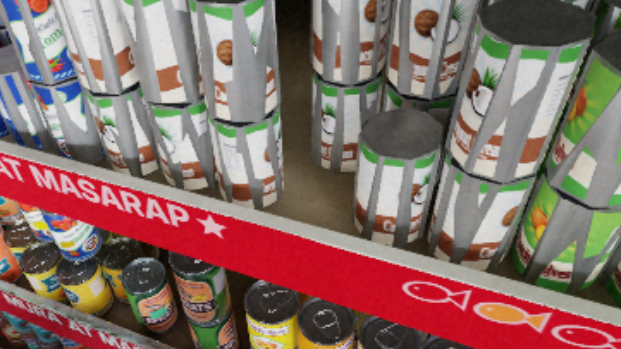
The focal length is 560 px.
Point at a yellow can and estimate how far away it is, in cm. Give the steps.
Pixel: (332, 348)
Edges: (298, 341), (352, 341)
Apparent span = 352 − 298 = 54 px
True span ≈ 5.0 cm
Depth = focal length × true span ÷ apparent span = 560 × 5.0 ÷ 54 = 51.9 cm
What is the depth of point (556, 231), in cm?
32.7
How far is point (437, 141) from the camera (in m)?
0.346
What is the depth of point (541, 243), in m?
0.340
